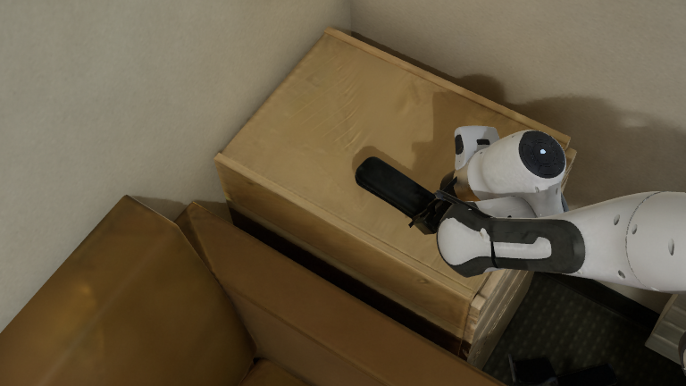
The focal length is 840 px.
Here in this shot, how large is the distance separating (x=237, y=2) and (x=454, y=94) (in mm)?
468

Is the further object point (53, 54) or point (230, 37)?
point (230, 37)

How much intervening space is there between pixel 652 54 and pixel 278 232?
0.769m

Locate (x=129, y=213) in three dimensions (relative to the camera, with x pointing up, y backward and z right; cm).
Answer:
(-3.3, -138.0, -35.1)

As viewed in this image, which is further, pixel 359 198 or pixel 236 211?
pixel 236 211

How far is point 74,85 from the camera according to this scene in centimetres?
116.3

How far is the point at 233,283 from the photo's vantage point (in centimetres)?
148.9

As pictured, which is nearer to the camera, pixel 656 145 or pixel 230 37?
pixel 230 37

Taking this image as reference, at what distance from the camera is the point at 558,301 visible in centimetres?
216.6

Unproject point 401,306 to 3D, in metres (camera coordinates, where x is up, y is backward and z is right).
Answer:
(-0.217, -1.598, 0.112)

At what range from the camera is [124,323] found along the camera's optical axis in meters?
1.323

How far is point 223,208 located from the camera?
68.89 inches

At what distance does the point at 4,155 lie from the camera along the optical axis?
110.7 cm

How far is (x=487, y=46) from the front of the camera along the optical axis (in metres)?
1.669

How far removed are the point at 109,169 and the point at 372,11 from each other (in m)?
0.729

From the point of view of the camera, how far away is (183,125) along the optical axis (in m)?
1.460

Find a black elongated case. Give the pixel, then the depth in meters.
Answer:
[410,202], 1.401 meters

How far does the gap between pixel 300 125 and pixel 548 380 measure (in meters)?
0.931
